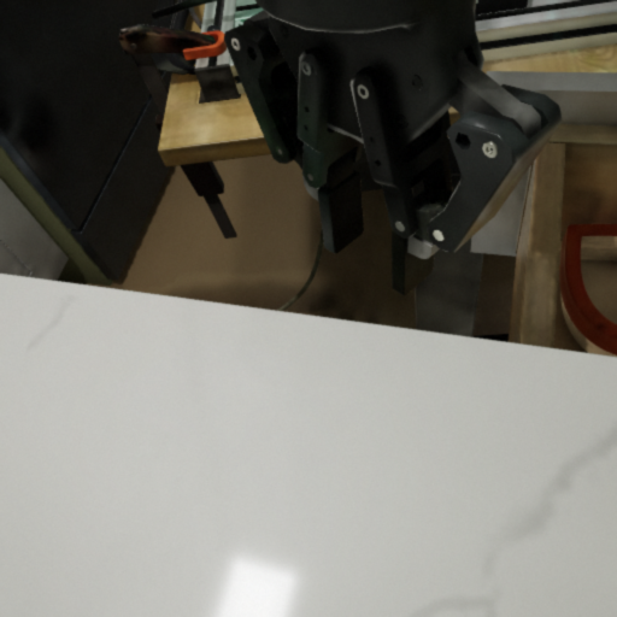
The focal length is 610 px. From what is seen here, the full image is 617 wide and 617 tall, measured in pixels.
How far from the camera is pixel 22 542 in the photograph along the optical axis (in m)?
0.235

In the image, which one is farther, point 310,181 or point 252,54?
point 310,181

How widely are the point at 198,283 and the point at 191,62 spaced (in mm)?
803

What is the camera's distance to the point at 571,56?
0.602m

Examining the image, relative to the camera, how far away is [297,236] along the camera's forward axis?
58.20 inches

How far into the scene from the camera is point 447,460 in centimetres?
22.2

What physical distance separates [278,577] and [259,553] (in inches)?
0.43

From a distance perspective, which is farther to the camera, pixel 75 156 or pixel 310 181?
pixel 75 156

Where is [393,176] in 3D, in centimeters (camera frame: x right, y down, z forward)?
(3.0, -4.7, 21.8)

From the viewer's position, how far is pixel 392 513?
8.51 inches

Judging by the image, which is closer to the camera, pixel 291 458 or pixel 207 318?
pixel 291 458

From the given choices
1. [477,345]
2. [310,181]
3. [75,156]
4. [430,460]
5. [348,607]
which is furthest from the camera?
[75,156]

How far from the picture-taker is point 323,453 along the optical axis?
0.232m

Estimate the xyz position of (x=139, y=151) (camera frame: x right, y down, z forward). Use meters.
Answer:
(-0.413, -0.384, 1.494)

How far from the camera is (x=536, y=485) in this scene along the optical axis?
0.213 m

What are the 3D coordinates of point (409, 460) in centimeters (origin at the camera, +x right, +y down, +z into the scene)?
(3.7, 5.6, 22.5)

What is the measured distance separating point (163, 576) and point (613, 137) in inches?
14.79

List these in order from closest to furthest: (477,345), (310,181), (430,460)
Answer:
(430,460)
(477,345)
(310,181)

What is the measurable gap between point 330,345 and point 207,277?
4.045ft

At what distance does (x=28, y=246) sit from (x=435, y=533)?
124.6 cm

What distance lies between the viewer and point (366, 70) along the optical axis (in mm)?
199

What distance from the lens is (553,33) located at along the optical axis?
601 mm

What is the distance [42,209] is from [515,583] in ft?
4.166
